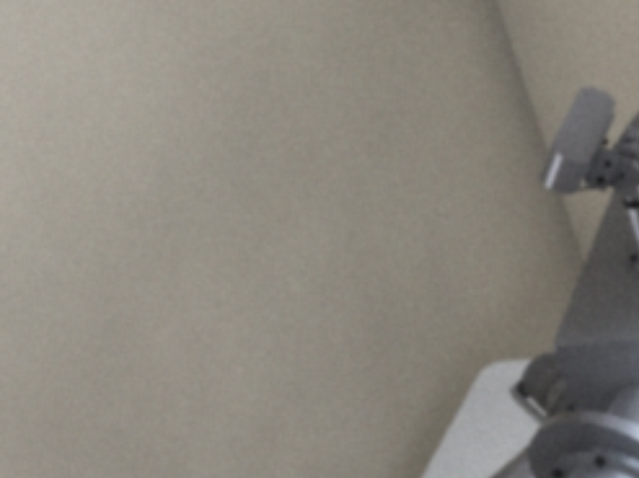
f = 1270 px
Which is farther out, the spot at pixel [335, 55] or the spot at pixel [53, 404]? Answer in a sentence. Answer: Of the two, the spot at pixel [335, 55] and the spot at pixel [53, 404], the farther is the spot at pixel [335, 55].
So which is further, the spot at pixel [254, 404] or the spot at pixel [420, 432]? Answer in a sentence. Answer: Of the two, the spot at pixel [254, 404] and the spot at pixel [420, 432], the farther is the spot at pixel [420, 432].
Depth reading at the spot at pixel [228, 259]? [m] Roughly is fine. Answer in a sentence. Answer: The z-distance from the camera to the spot at pixel [228, 259] is 2.3 m.
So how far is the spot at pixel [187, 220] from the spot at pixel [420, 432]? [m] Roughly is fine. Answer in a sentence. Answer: A string stretched from the spot at pixel [187, 220] to the spot at pixel [420, 432] would measure 0.9 m.
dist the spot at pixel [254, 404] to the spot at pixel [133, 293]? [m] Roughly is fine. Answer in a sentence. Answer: The spot at pixel [254, 404] and the spot at pixel [133, 293] sit about 0.4 m from each other.
